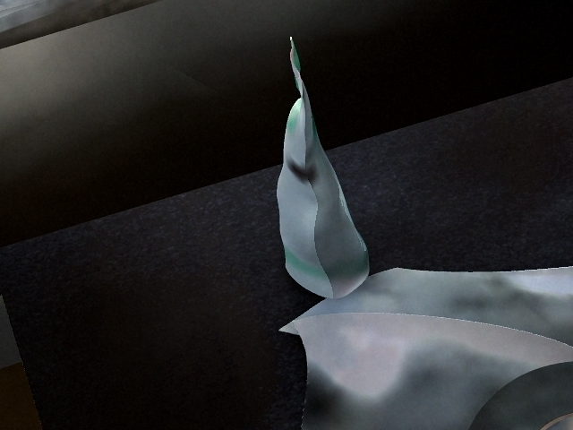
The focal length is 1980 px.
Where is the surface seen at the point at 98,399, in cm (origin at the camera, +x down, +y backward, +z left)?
(11.8, -126.4, 12.0)

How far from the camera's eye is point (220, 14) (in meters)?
1.967

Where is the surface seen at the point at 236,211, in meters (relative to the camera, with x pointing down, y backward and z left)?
(-0.002, -1.359, 0.034)

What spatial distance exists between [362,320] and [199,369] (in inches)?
4.33

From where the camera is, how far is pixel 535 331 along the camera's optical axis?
127.0cm

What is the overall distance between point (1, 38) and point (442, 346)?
751 mm

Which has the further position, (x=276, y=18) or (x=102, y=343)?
(x=276, y=18)

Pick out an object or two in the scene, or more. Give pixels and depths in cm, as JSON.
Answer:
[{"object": "crumpled upright packaging", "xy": [316, 197], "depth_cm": 121.0}]

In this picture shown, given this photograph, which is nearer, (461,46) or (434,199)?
(434,199)

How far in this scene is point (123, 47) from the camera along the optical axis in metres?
1.952

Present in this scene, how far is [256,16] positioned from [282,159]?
218 mm

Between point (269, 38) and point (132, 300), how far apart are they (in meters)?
0.744

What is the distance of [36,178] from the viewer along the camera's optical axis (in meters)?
2.039

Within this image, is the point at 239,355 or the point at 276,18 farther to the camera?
the point at 276,18

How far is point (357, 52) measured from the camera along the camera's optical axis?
2.075m

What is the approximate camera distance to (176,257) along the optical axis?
133.6 centimetres

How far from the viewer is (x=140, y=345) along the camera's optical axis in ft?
4.231

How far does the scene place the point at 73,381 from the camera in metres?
1.275
